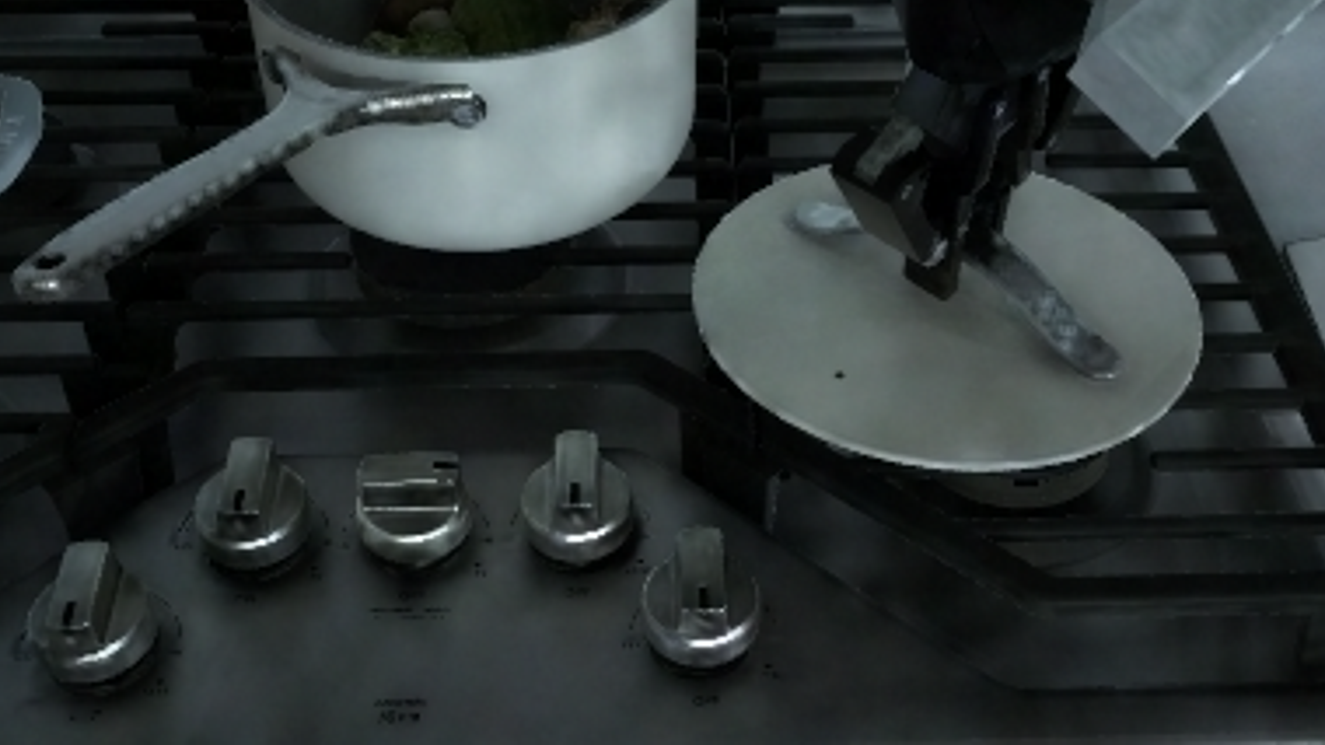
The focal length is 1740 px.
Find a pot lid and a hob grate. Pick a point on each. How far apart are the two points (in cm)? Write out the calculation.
Pot lid: pixel (844, 327), depth: about 67.2 cm
Hob grate: pixel (138, 400), depth: about 69.5 cm
Offset across the image: about 28.3 cm
Depth offset = 69.5 - 67.2 = 2.3 cm
Distance = sqrt(offset across the image^2 + depth offset^2) = sqrt(28.3^2 + 2.3^2) = 28.4 cm
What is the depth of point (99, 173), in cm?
82.5
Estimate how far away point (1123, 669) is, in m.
0.674
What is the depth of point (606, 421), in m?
0.785
